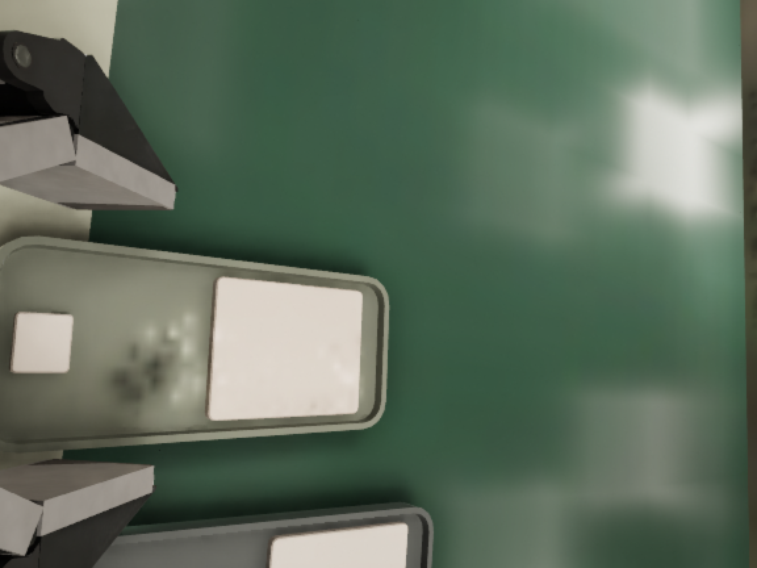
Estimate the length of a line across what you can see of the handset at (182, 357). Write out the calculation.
True size ~ 5.0 cm
Endpoints: (174, 441), (192, 255)
Apparent size = sqrt((192 - 174)**2 + (441 - 255)**2) = 187 px
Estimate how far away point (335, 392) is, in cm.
20.1
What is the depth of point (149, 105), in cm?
18.4
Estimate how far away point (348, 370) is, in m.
0.205
